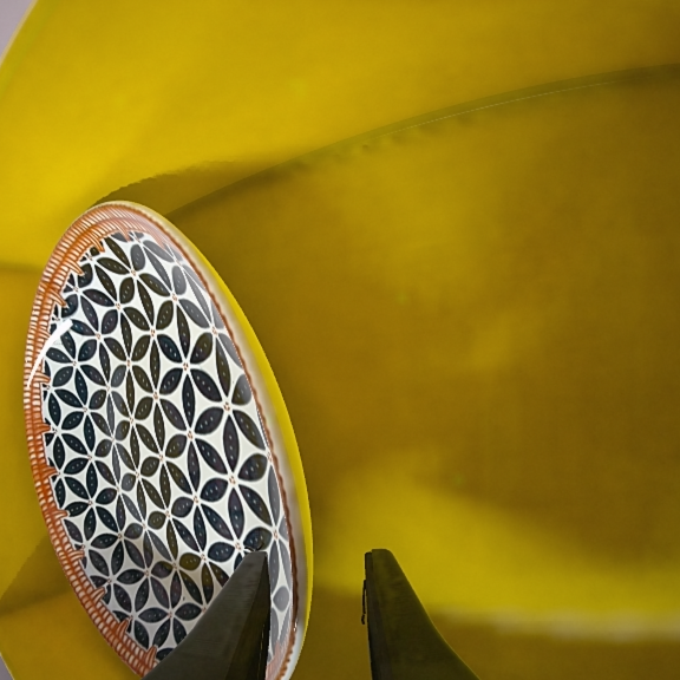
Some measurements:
approach-axis distance from fingertips to point (351, 587): 2.3 cm
approach-axis distance from fingertips to point (325, 521): 3.7 cm
left-right and up-down from the gripper's centerline to point (351, 587): 1.1 cm to the right, 3.8 cm down
lateral gap from the jaws to point (325, 521): 0.3 cm to the right
